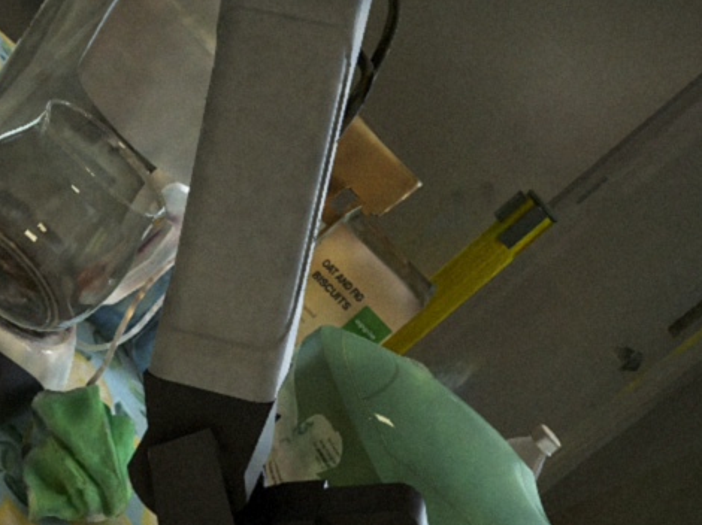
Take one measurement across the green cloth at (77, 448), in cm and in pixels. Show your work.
Actual size ~ 9.4 cm
Edges: (76, 520), (79, 387)
Size in the image = sqrt((79 - 76)**2 + (520 - 387)**2) = 133 px
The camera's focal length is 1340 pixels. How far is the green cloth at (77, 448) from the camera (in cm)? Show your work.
Depth = focal length * actual size / size in the image = 1340 * 9.4 / 133 = 94.7 cm
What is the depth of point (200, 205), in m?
0.559
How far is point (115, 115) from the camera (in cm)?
89.2
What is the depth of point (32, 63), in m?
0.953
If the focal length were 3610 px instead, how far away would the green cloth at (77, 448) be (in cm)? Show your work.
Depth = focal length * actual size / size in the image = 3610 * 9.4 / 133 = 255.1 cm
